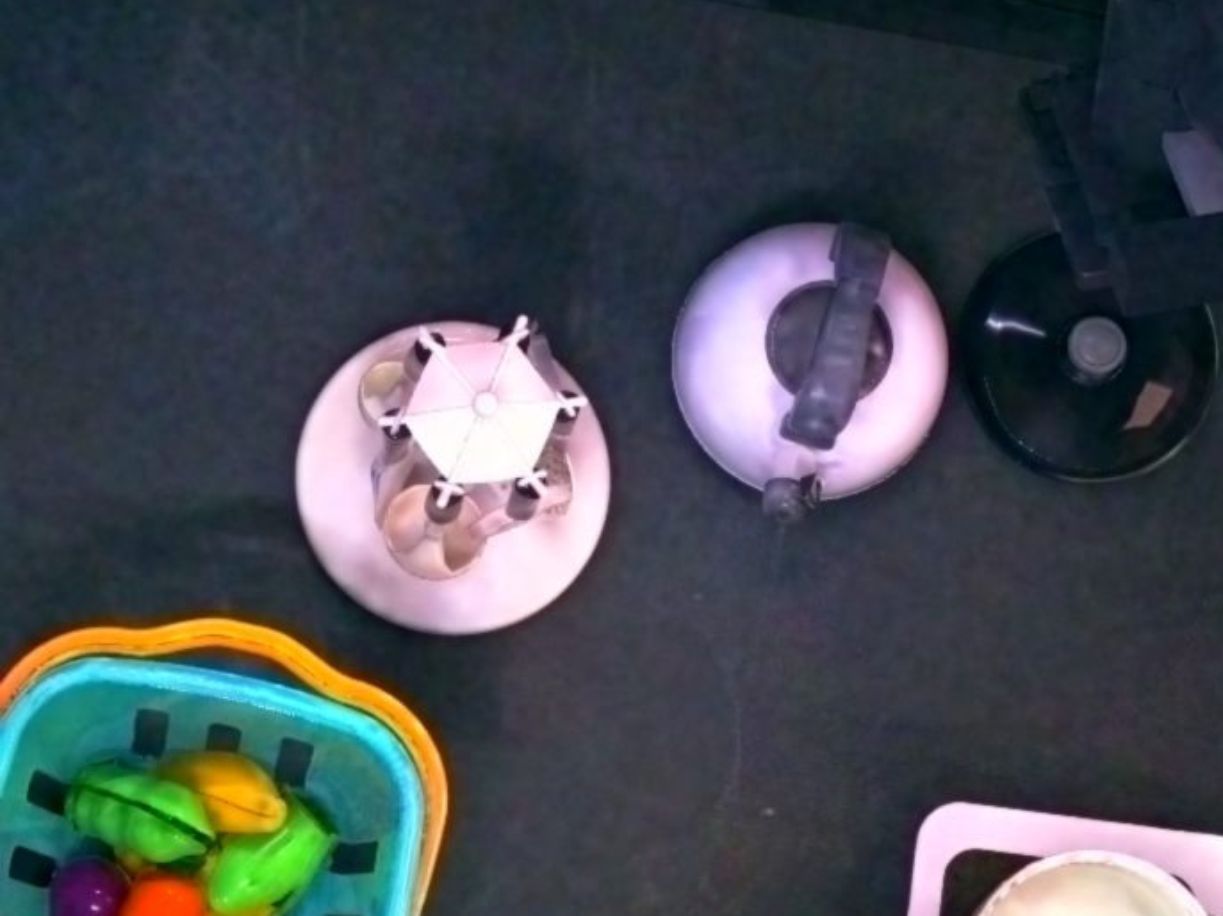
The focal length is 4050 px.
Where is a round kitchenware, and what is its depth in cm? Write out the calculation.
Pixel: (738, 389)
Edge pixels: (733, 246), (887, 477)
Apparent size = √((887 − 733)² + (477 − 246)²) = 278 px
Physical size ≈ 12.3 cm
Depth = focal length × physical size / apparent size = 4050 × 12.3 / 278 = 179.2 cm
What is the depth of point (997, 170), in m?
1.866
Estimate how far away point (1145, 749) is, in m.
1.835
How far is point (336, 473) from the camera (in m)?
1.795
